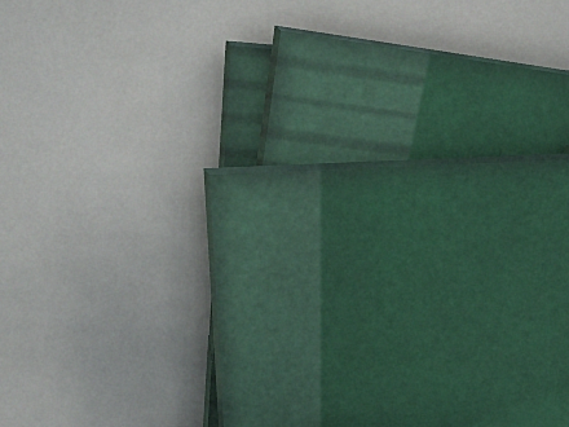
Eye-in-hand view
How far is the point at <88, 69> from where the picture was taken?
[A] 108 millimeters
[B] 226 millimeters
A
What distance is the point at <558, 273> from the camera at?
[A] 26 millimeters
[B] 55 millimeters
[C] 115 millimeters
C
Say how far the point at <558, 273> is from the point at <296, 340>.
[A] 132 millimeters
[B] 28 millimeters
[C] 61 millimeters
C
